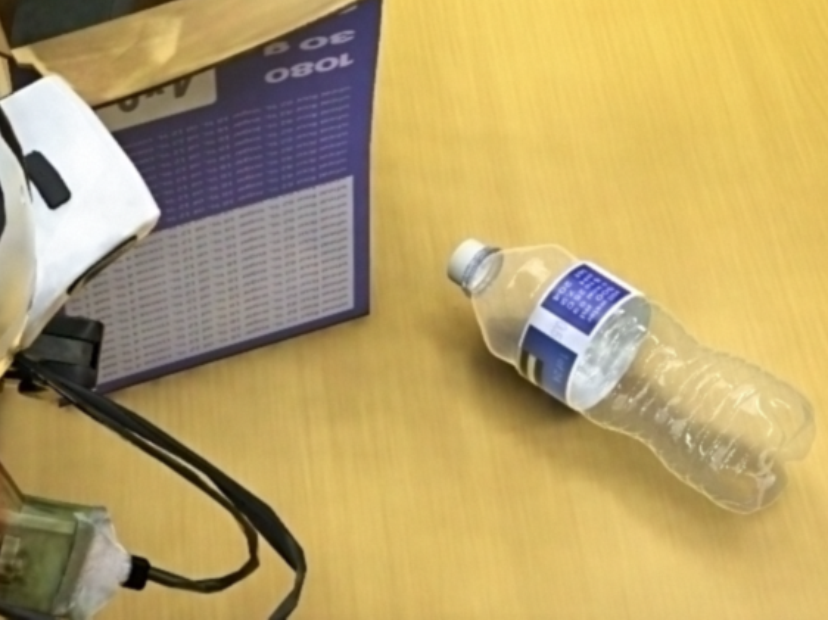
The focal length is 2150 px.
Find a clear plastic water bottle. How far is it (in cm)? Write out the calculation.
Location: (626, 383)
Opposite edges: (467, 266), (786, 463)
Apparent size = √((786 - 467)² + (463 - 266)²) = 375 px
Physical size ≈ 18.8 cm
Distance = focal length · physical size / apparent size = 2150 · 18.8 / 375 = 107.8 cm
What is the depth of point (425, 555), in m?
1.012
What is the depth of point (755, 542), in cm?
102.6
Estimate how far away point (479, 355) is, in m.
1.101
